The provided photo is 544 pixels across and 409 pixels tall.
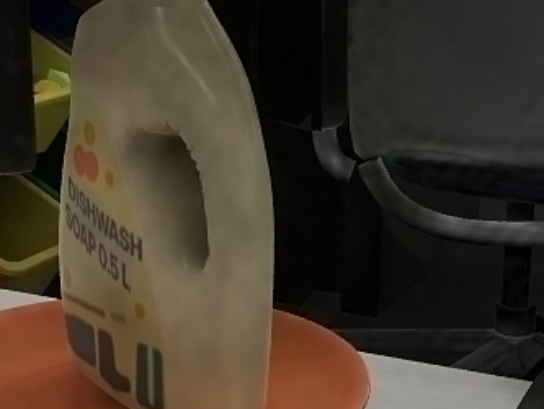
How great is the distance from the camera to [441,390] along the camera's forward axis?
1.294 ft

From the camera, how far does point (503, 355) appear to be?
71.73 inches

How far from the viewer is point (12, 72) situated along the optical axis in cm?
20.5

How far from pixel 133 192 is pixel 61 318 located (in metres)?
0.069

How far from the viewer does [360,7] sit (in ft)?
5.543

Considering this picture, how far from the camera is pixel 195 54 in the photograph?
0.727 feet

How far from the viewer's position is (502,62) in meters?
1.653

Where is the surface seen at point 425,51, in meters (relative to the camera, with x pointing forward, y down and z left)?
(1.677, -0.206, -0.207)

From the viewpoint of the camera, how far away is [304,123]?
0.251 meters

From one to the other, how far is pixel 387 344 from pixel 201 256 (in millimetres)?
1748

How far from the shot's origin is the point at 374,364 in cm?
41.6

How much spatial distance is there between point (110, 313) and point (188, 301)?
0.025m

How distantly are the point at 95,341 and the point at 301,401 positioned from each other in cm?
4.3

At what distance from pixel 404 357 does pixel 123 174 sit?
197.7 cm

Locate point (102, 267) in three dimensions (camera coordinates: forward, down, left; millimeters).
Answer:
(241, 12, 33)

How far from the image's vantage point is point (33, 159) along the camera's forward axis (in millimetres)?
211

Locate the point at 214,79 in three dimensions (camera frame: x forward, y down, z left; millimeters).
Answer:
(220, -22, 10)
